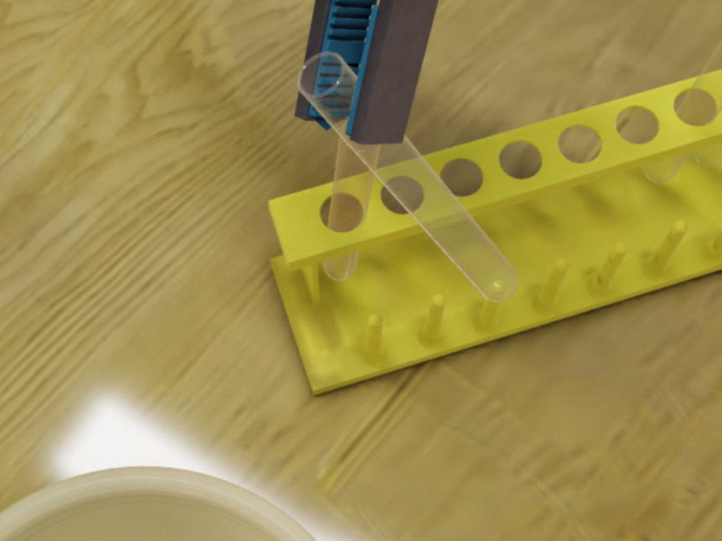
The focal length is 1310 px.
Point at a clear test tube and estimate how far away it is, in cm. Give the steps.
Pixel: (440, 208)
Opposite edges: (392, 194), (427, 162)
Apparent size = √((427 − 392)² + (194 − 162)²) = 47 px
True size ≈ 1.8 cm
Distance from the camera = focal length × true size ÷ apparent size = 1310 × 1.8 ÷ 47 = 50.2 cm
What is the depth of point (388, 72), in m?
0.452
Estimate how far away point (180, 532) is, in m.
0.664
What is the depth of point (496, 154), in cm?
66.3
